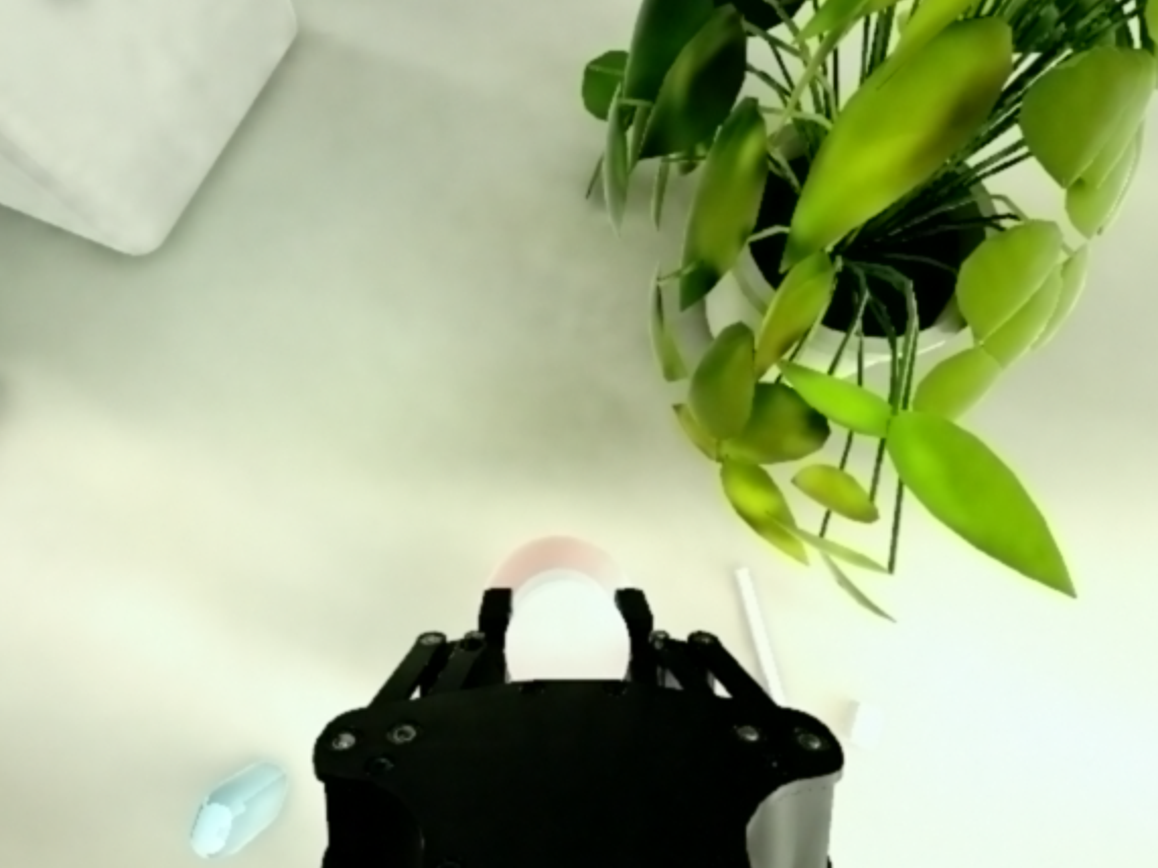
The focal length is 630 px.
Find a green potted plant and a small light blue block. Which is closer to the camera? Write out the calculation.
Green potted plant: at (828, 211), depth ≈ 23.0 cm
Small light blue block: at (222, 824), depth ≈ 30.4 cm
Depths: 23.0 < 30.4
Answer: green potted plant
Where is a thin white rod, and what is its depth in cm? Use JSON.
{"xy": [747, 599], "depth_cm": 38.8}
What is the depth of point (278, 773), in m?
0.356
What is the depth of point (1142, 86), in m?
0.246
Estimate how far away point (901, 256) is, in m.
0.330
